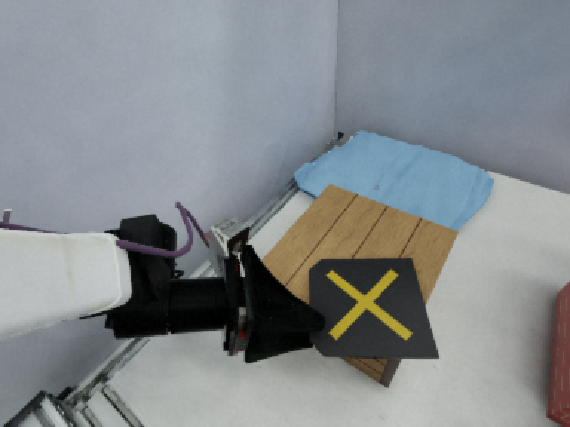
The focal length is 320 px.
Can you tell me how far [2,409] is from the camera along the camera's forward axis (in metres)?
0.396

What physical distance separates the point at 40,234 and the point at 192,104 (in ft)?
1.091

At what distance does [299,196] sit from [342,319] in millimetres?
338

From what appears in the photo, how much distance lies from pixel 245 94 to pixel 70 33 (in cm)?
27.1

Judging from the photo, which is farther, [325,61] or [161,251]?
[325,61]

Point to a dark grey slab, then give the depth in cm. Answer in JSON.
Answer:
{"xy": [361, 301], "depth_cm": 36.5}

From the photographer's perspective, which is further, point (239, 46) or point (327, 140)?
point (327, 140)

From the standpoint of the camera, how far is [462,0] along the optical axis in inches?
21.27

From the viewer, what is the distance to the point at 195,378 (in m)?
0.423

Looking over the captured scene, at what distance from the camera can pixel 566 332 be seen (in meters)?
0.389

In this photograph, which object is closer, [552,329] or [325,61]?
[552,329]

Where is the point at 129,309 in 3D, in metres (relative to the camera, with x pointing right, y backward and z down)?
(-0.142, -0.291, 0.088)

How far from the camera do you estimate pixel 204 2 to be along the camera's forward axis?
41.3 centimetres

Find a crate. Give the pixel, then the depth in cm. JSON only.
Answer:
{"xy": [345, 230], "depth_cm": 44.7}

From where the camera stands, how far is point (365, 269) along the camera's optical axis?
39.5 centimetres

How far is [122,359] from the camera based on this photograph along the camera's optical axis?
0.486m

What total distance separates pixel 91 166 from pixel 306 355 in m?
0.361

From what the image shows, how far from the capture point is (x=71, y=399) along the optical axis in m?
0.454

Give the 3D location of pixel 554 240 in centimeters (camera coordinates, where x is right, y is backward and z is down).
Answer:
(44.5, -52.3, 4.5)
